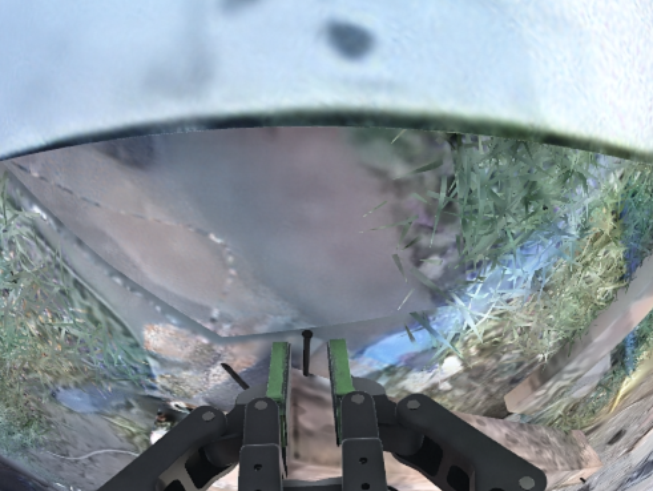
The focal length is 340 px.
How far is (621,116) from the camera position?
0.191ft

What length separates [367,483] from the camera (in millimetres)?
73

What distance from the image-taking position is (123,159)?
0.106m

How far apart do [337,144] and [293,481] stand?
0.342ft

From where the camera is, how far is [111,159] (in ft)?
0.347

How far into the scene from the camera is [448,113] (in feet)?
0.198

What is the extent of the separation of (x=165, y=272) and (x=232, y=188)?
0.052m

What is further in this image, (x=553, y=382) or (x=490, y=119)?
(x=553, y=382)

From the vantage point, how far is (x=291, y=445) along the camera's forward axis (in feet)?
0.432

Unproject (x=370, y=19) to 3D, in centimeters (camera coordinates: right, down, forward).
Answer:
(0.8, -4.1, 5.2)

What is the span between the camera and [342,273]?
135 mm

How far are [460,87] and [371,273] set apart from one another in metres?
0.088

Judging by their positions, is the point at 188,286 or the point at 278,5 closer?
the point at 278,5

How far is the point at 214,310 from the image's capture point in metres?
0.147

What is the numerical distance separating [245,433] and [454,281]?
10.1 centimetres

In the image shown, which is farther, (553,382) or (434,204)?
(553,382)

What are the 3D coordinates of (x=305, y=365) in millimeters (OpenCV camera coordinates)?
(-11, 63, 171)
